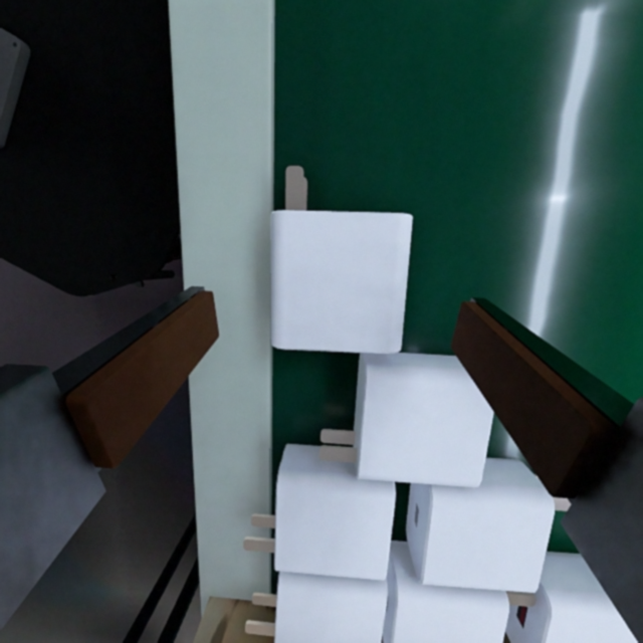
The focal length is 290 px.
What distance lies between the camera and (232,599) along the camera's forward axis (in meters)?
0.164

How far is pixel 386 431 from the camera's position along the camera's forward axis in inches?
4.43

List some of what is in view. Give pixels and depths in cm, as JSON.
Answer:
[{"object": "white charger", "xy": [359, 261], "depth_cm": 10.1}]

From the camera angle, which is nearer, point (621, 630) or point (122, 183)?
point (621, 630)

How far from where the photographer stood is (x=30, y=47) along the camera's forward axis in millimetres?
458

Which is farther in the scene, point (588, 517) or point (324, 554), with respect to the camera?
point (324, 554)

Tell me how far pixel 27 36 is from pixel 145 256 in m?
0.370

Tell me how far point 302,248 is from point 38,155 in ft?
2.173

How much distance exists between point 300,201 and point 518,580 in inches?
7.06

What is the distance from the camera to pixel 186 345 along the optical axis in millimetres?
69

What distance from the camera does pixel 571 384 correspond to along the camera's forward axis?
0.046 meters

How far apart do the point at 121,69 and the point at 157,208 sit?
0.692 ft

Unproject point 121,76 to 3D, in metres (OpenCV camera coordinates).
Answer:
(-0.319, -0.389, 0.460)

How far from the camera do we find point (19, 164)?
49.3 centimetres

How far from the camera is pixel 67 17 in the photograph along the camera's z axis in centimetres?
44.7

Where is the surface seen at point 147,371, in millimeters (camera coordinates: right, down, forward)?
(-33, 9, 54)

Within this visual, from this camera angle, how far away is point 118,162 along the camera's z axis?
0.485 meters
